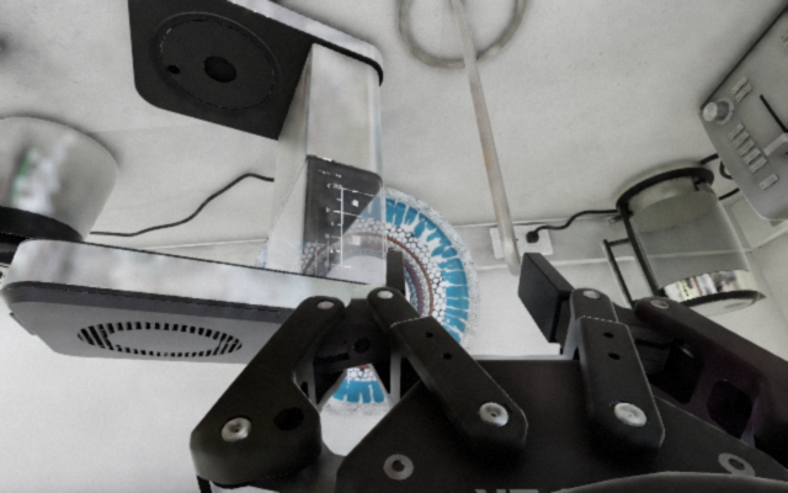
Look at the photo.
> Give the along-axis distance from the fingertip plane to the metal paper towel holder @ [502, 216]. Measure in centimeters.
About 12.7 centimeters
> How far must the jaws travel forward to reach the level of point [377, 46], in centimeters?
About 36.6 centimeters
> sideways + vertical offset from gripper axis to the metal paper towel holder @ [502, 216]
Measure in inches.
2.2 inches to the right and 0.6 inches down
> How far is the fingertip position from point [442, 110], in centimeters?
About 44.5 centimeters
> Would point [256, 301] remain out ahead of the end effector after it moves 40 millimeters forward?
Yes
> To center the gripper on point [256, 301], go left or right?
Left
